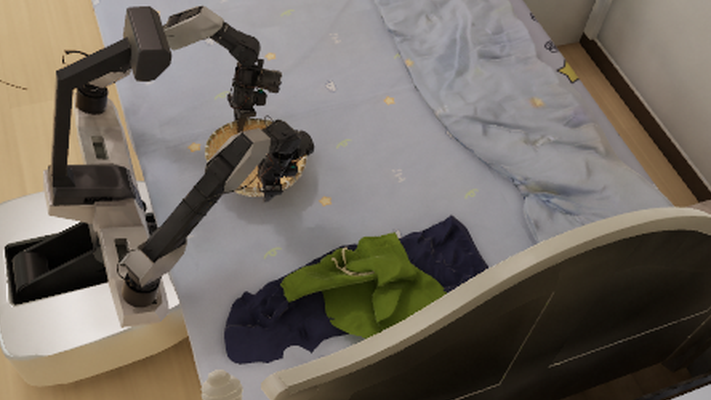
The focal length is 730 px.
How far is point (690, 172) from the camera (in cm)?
283.5
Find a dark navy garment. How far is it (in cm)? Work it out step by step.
Location: (261, 316)
Edges: (225, 345), (325, 302)
Size in the image = sqrt((325 - 225)^2 + (345 - 302)^2) = 109 px
Real size: about 27.6 cm
Depth = focal length * real size / size in the image = 730 * 27.6 / 109 = 184.8 cm
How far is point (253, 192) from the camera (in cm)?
200.1
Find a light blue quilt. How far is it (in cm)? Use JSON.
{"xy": [445, 55], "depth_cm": 244.3}
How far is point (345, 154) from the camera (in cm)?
220.5
